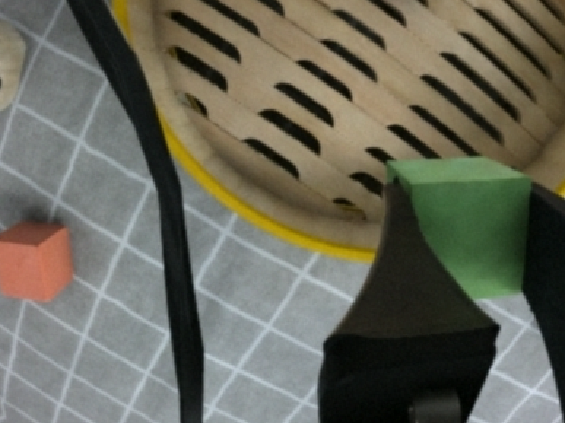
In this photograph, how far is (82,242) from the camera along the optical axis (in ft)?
0.781

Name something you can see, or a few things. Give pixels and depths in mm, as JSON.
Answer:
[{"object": "orange red block", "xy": [28, 260], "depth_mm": 206}]

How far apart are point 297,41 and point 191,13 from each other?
4.8cm

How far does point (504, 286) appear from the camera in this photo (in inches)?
4.25

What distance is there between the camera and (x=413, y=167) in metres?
0.121

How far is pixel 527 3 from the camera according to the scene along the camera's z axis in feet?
0.538

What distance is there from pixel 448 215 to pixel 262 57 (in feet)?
0.371

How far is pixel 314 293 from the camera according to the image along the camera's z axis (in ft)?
0.780

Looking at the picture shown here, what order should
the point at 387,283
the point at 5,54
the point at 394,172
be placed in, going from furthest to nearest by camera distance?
the point at 5,54
the point at 394,172
the point at 387,283

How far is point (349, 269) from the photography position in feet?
0.765

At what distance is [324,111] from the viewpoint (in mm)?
210

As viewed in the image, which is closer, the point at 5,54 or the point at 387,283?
the point at 387,283

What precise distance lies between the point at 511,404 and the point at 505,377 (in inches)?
1.17

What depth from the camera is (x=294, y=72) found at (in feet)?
0.590

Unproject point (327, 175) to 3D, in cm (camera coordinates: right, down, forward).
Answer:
(2.0, -1.6, 19.3)

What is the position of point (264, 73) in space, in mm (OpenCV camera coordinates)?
(-8, -59, 181)

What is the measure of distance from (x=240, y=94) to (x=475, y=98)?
0.105 meters

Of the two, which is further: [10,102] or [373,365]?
[10,102]
